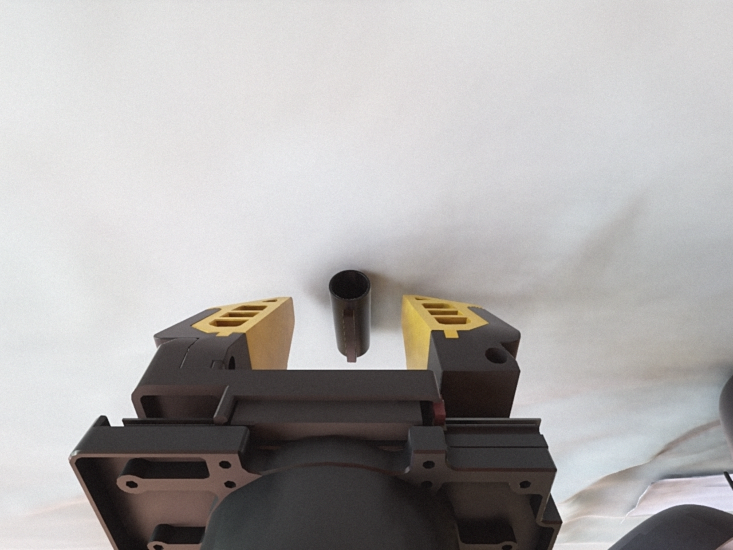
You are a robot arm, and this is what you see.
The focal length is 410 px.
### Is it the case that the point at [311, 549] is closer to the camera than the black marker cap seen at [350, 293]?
Yep

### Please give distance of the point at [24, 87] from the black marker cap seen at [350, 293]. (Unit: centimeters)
Looks like 12.7 centimeters.

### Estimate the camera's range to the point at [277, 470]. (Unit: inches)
Looks like 3.2 inches.

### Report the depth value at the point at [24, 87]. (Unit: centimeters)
Approximately 11.7 centimeters.

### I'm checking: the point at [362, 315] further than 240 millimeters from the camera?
Nope

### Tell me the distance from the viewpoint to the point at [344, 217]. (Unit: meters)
The camera is 0.154 meters from the point at [344, 217].

